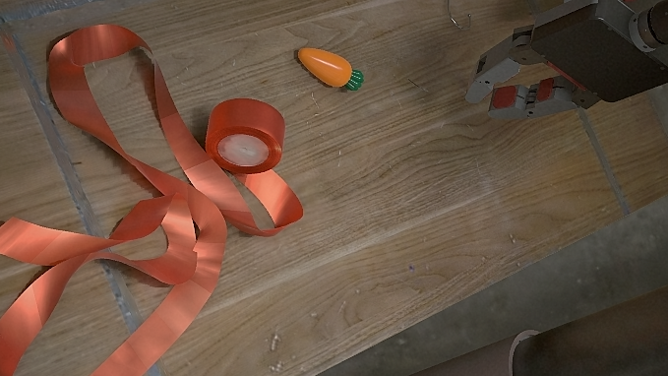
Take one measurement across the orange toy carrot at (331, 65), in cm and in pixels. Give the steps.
Actual span ≈ 3.5 cm
Opposite edges: (323, 81), (337, 55)
Apparent span = √((337 - 323)² + (81 - 55)²) = 30 px
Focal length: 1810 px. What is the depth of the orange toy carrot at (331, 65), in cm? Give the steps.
Distance from the camera = focal length · actual span / apparent span = 1810 · 3.5 / 30 = 211.2 cm
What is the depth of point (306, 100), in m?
2.166
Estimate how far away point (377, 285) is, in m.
2.146
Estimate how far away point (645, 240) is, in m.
2.894
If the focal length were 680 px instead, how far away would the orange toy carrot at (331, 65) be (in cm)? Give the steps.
Distance from the camera = focal length · actual span / apparent span = 680 · 3.5 / 30 = 79.3 cm
